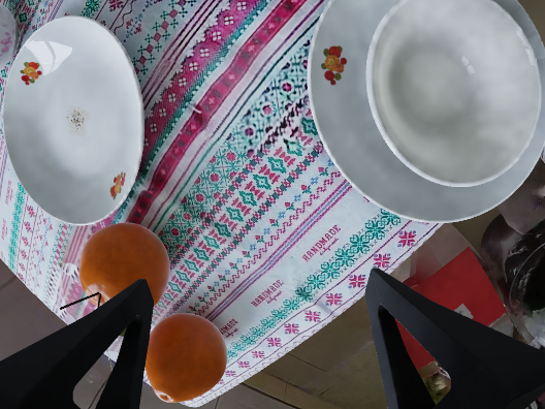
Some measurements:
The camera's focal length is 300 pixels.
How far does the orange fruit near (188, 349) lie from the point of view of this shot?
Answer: In this image, the depth of the orange fruit near (188, 349) is roughly 0.225 m.
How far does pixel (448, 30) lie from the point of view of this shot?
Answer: In this image, the depth of pixel (448, 30) is roughly 0.141 m.
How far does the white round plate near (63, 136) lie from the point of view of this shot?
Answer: In this image, the depth of the white round plate near (63, 136) is roughly 0.225 m.
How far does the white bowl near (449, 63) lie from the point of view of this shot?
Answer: In this image, the depth of the white bowl near (449, 63) is roughly 0.161 m.
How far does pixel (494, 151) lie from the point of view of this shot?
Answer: In this image, the depth of pixel (494, 151) is roughly 0.142 m.
